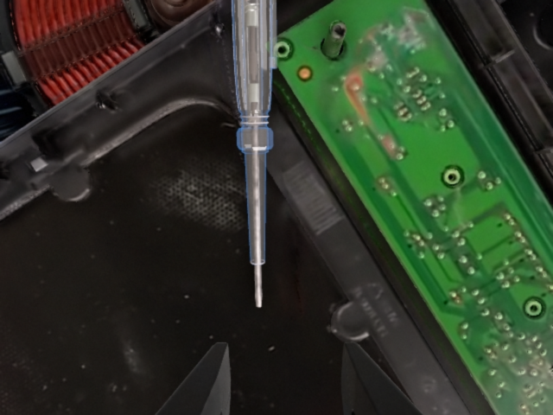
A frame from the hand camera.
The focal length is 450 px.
Q1. The clear screwdriver at (x=257, y=60) from pixel (x=492, y=216), distance in m? Tell me briefly.
A1. About 0.111 m, straight-line.

Q2. Pixel (x=332, y=357) from pixel (x=211, y=196), distance in m? Tell me briefly.
A2. About 0.088 m, straight-line.

Q3. Pixel (x=469, y=254) from pixel (x=231, y=296), distance in m? Tell me briefly.
A3. About 0.101 m, straight-line.

